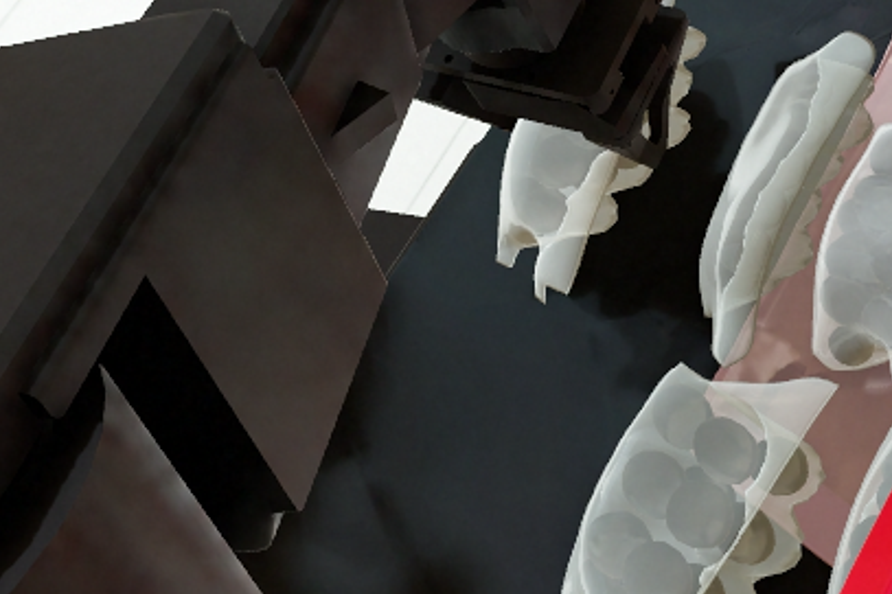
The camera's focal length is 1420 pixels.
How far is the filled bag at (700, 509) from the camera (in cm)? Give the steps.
Actual size ≈ 8.2 cm
Endpoints: (600, 479), (803, 541)
Size in pixels = sqrt((803 - 600)^2 + (541 - 479)^2) = 212 px
Distance from the camera = focal length * actual size / size in pixels = 1420 * 8.2 / 212 = 54.9 cm
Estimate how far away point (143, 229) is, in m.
0.279
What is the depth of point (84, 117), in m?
0.302
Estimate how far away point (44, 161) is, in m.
0.291
